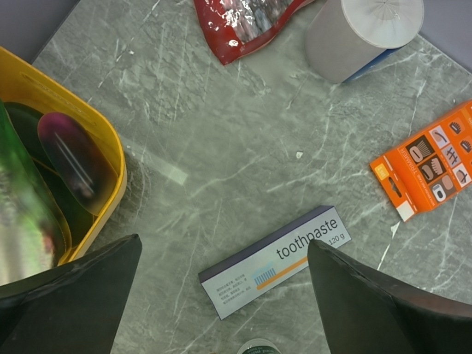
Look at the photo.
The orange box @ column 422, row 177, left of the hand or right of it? right
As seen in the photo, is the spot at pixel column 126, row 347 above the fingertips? no
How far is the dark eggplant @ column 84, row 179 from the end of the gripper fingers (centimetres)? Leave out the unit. 18.5
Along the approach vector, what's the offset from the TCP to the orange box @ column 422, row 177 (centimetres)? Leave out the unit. 21.9
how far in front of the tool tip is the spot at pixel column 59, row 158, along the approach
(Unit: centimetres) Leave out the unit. 12.2
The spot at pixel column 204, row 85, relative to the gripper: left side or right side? left
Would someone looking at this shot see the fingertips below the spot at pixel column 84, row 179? yes
